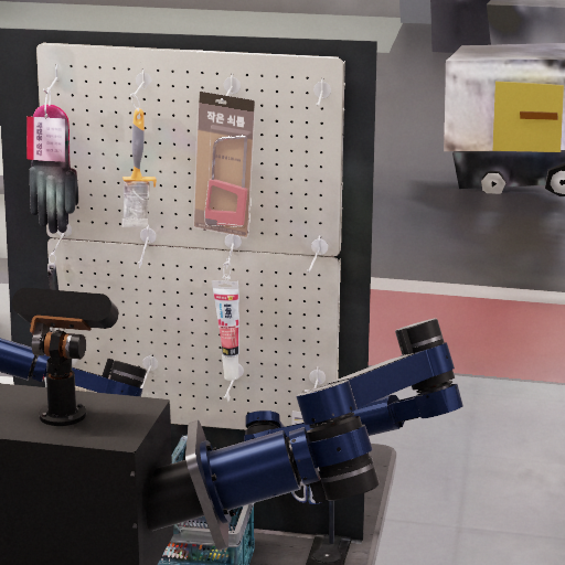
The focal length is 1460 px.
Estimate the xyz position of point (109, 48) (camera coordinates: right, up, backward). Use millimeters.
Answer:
(-333, 452, -2804)

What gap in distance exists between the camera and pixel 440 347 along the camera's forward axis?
7.883 feet

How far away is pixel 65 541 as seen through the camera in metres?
2.189

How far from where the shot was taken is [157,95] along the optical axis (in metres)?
2.821

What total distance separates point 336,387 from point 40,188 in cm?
91.7

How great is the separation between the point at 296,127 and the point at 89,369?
2.302 ft

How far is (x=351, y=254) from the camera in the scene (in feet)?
9.567

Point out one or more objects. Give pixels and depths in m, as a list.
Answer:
- small hacksaw (225, 185): 2.761 m

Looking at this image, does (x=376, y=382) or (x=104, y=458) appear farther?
(x=376, y=382)

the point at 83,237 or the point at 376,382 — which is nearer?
the point at 376,382

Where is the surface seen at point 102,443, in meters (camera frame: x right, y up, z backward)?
(-0.265, -0.236, -2.136)

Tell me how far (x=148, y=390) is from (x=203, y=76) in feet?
2.265

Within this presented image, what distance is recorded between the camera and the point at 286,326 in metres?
2.955

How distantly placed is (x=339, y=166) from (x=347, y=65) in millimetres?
192

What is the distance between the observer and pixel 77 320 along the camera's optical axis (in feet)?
7.083

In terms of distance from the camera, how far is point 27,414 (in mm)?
2224

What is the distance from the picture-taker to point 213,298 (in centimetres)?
295.9
